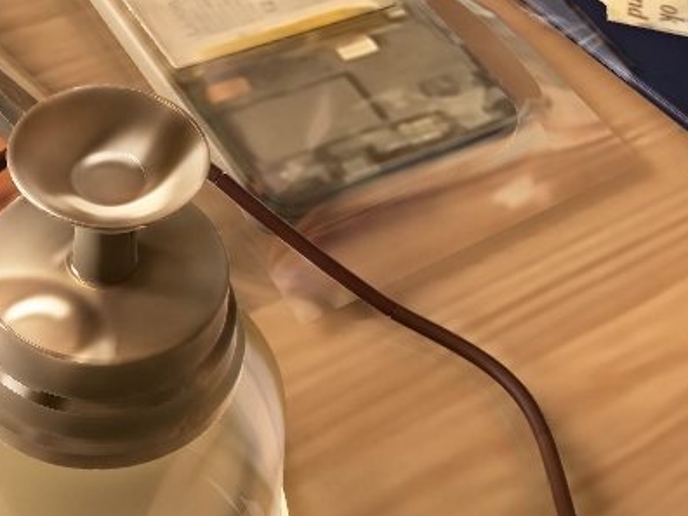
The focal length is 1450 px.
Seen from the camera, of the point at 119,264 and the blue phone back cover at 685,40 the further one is the blue phone back cover at 685,40.
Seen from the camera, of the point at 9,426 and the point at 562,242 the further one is the point at 562,242.
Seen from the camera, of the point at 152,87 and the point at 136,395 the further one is the point at 152,87.
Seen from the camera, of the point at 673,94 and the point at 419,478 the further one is the point at 673,94.
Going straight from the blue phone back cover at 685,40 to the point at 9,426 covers 24 centimeters.
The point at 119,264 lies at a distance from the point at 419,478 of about 11 centimeters.
